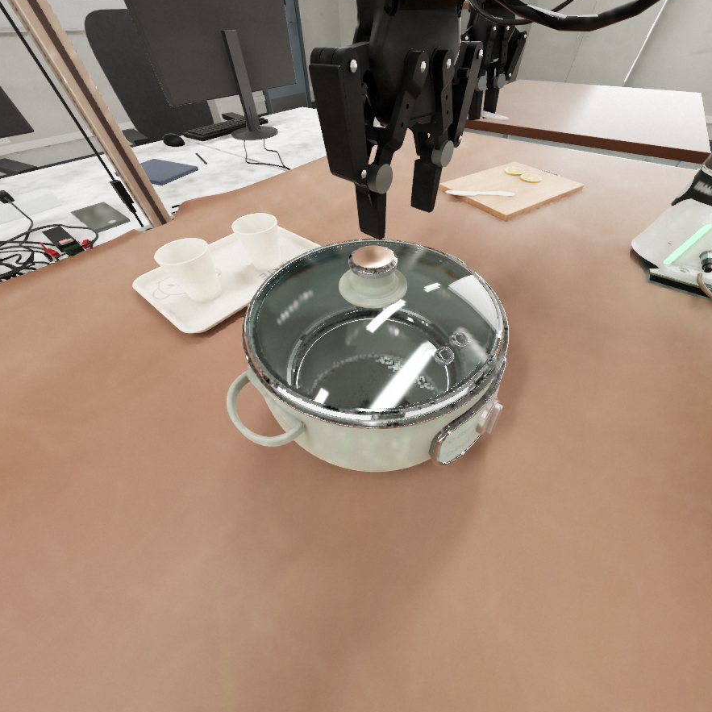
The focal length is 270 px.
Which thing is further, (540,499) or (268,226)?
(268,226)

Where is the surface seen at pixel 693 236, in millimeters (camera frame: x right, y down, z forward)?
(574, -203, 426)

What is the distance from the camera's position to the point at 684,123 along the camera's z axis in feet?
3.705

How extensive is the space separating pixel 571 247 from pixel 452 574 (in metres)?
0.655

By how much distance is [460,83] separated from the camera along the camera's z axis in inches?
7.58

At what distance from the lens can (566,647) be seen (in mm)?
214

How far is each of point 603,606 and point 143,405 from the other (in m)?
0.531

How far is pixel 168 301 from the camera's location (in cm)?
50.1

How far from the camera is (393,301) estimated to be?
22.4 centimetres

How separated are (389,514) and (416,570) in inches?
1.97

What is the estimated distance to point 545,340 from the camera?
1.331 feet

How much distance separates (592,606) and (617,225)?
30.45 inches

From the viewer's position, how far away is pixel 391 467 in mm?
244

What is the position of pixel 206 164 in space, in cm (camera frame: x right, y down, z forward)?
(-51.8, -67.5, 97.9)

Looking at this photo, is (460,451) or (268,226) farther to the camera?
(268,226)

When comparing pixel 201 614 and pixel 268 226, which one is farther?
pixel 268 226

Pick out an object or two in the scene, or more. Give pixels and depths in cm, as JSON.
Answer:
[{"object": "glass pot lid", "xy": [424, 344], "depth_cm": 20.8}, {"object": "cooking pot", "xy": [354, 449], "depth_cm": 21.8}, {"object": "wooden cutting board", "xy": [526, 198], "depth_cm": 67.9}, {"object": "white cup", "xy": [265, 243], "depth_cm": 49.5}]

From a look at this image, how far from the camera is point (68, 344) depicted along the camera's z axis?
0.452 metres
